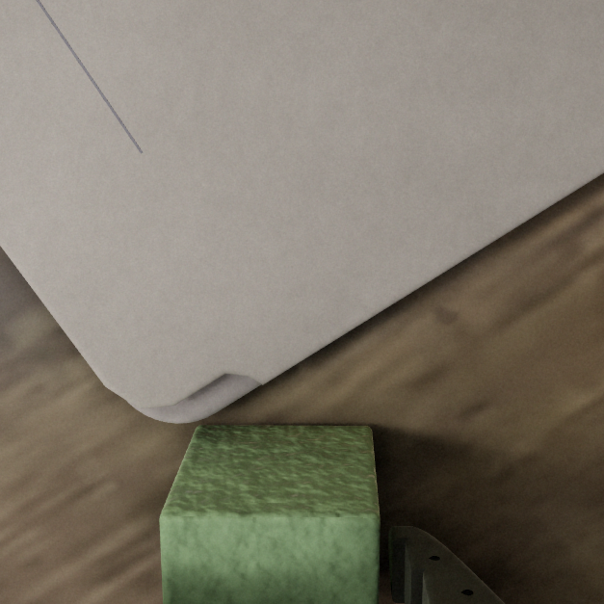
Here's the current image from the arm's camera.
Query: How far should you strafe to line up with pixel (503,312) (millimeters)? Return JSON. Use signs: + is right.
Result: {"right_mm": 38}
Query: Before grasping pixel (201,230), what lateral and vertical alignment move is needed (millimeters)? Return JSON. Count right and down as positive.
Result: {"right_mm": -16, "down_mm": -53}
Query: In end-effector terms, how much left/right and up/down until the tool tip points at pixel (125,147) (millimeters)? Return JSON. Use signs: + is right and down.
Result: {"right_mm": -28, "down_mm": -67}
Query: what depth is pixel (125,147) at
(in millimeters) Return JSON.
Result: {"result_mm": 133}
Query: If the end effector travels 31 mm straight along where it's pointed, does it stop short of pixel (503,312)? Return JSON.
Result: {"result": false}
